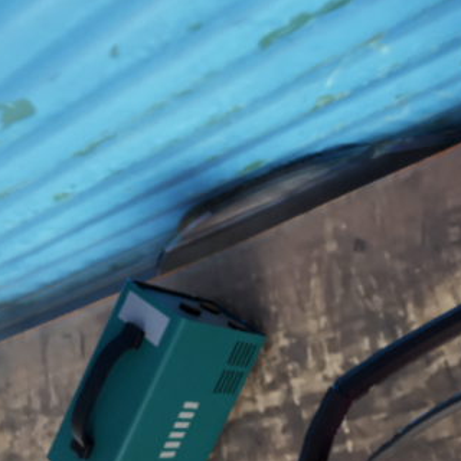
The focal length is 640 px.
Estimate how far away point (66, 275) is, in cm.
106.2
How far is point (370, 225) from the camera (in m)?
0.717
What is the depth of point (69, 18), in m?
0.527
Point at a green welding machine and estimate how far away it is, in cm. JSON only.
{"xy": [147, 409], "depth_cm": 66.0}
